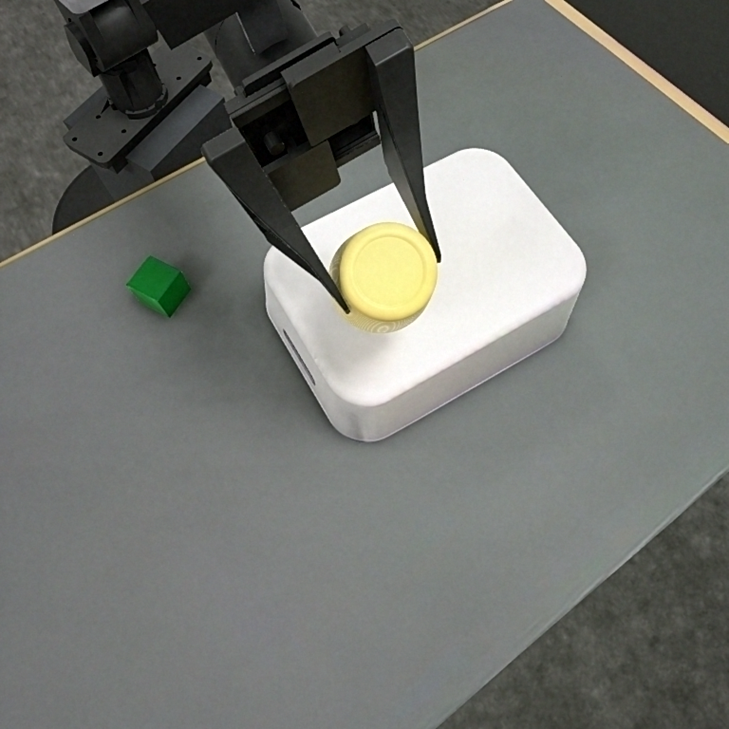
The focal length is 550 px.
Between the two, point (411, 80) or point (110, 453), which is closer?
point (411, 80)

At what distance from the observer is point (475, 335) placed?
0.467 m

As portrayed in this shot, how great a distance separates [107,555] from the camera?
486mm

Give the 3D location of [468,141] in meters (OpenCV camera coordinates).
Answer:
(0.126, -0.269, 0.660)

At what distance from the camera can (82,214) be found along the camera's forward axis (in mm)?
1281

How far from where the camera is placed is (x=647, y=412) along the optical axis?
538 millimetres

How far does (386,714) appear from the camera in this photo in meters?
0.443

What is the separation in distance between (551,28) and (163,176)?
54.6 cm

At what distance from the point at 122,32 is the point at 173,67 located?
0.142 meters

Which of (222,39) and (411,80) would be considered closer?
(411,80)

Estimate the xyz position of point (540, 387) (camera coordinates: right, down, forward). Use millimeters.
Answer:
(176, 23, 546)

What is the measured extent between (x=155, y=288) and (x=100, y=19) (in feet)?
0.862

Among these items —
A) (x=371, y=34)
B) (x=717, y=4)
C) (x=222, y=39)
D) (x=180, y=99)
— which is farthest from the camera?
(x=717, y=4)

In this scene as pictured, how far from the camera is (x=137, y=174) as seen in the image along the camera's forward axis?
672 millimetres

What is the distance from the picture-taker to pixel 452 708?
1.460 ft

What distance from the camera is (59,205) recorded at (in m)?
1.293

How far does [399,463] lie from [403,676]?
177mm
